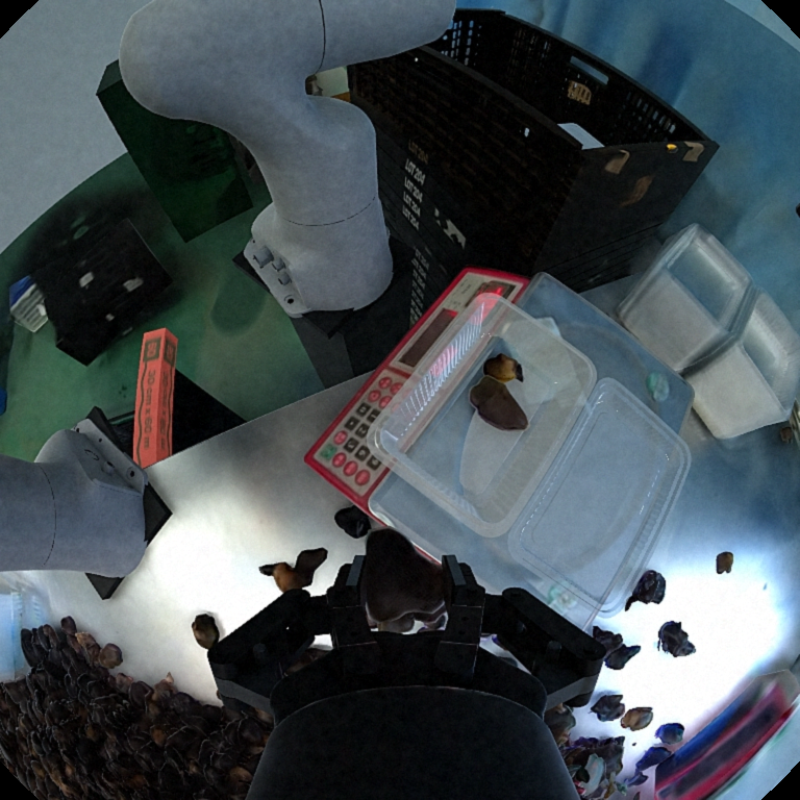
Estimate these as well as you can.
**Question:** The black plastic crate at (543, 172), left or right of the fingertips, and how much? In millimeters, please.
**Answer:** right 163 millimeters

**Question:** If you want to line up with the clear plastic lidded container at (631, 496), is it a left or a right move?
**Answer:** right

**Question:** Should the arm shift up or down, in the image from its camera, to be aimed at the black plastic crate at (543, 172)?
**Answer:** up

